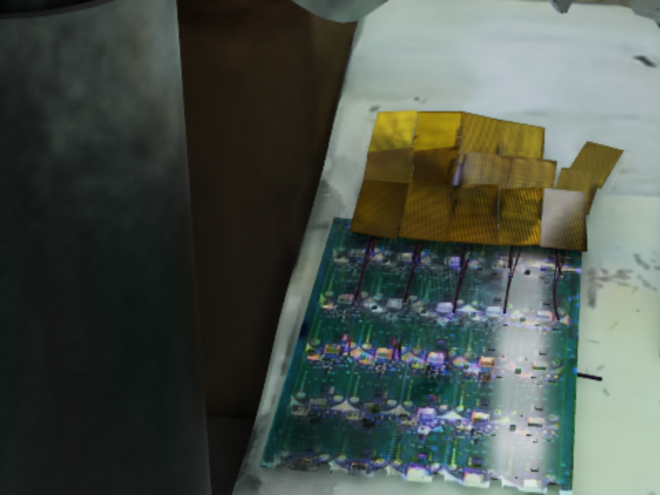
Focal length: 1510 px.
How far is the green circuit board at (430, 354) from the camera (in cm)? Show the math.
True span ~ 14.2 cm
Opposite edges: (297, 342), (577, 368)
Span in pixels = sqrt((577 - 297)**2 + (368 - 342)**2) = 281 px
Distance from the camera = focal length * true span / span in pixels = 1510 * 14.2 / 281 = 76.3 cm
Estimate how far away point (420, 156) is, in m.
0.91
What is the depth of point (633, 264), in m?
0.84
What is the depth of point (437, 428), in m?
0.71
